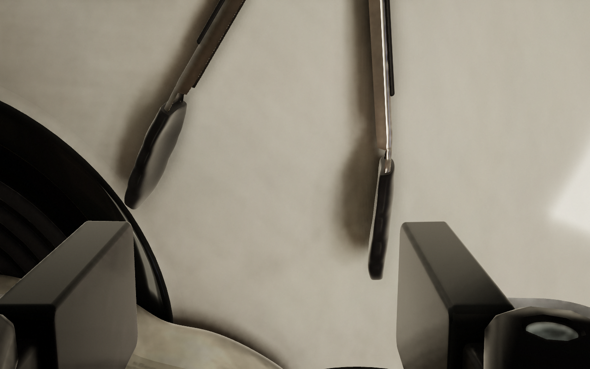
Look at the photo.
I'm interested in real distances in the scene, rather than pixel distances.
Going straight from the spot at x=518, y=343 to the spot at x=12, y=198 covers 11.6 inches.
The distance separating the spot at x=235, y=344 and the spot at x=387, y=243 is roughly 3.7 inches.
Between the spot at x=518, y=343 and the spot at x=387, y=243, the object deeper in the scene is the spot at x=387, y=243.
